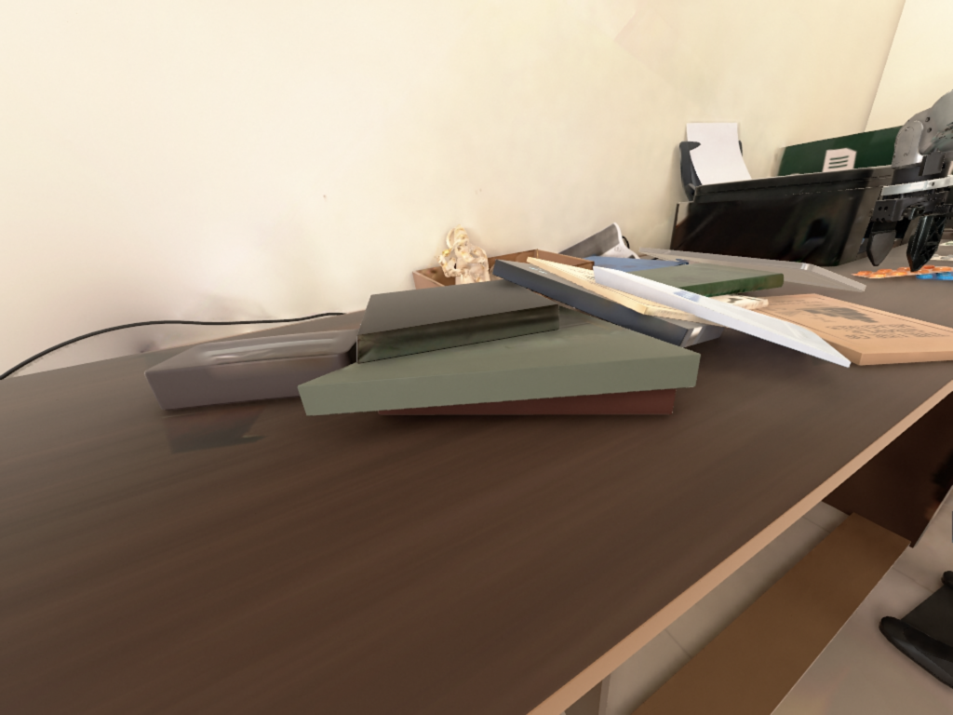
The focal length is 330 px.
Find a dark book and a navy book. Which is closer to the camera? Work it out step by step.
Dark book: at (513, 307), depth ≈ 28.5 cm
Navy book: at (568, 296), depth ≈ 32.3 cm
Comparison: 28.5 < 32.3
Answer: dark book
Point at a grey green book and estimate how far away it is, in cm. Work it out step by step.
Pixel: (402, 382)
Edge pixels: (341, 367), (669, 343)
Size in the image = sqrt((669 - 341)^2 + (367 - 343)^2) = 329 px
True size ≈ 24.1 cm
Distance from the camera = focal length * true size / size in the image = 330 * 24.1 / 329 = 24.2 cm
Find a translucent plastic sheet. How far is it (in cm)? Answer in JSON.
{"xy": [809, 271], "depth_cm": 40.8}
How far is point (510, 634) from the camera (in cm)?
12.5
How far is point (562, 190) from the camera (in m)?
0.746
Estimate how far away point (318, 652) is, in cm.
12.5
